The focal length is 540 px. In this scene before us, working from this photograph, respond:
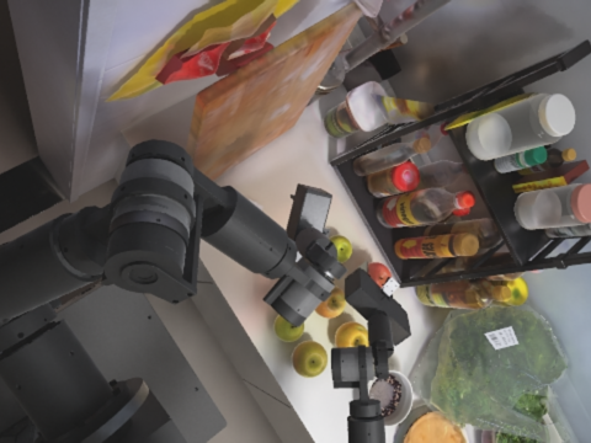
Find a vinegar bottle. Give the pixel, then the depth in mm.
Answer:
(427, 211), 1115 mm

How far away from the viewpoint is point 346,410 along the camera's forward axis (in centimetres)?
124.0

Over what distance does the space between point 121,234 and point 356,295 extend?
685mm

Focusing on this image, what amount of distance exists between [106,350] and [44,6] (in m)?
1.099

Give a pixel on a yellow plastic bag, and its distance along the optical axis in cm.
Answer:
[227,48], 75.5 cm

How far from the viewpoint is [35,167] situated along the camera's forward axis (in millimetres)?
1744

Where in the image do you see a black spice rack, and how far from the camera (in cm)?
(502, 202), 102.3 cm

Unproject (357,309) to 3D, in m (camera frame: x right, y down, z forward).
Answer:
(0.126, 0.178, 1.087)

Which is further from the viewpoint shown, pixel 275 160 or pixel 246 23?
pixel 275 160

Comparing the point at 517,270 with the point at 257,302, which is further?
the point at 257,302

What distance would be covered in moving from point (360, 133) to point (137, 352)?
2.807ft

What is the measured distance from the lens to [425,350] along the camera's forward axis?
1.338m

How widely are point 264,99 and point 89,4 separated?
17.57 inches

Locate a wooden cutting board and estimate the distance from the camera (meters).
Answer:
[285,94], 0.945 meters

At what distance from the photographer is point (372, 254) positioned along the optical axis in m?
1.302

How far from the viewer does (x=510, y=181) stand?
1.035 metres

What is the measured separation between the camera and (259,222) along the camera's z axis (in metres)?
0.606

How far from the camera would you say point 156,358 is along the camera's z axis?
5.032 feet

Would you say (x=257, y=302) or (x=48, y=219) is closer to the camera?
(x=257, y=302)

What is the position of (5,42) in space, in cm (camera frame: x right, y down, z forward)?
(-91.6, -56.7, 174.5)

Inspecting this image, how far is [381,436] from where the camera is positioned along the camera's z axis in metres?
0.929
